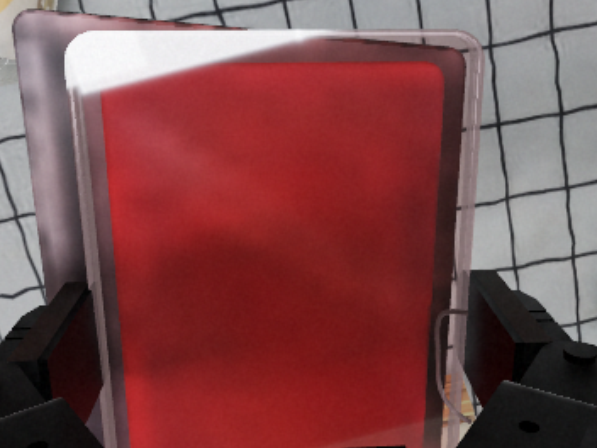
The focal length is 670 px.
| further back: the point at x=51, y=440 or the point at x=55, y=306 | The point at x=55, y=306 |
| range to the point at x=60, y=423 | 8.3 cm |
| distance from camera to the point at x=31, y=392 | 9.9 cm |
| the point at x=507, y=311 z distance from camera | 12.4 cm |
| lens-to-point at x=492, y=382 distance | 12.6 cm |
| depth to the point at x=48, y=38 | 12.8 cm |
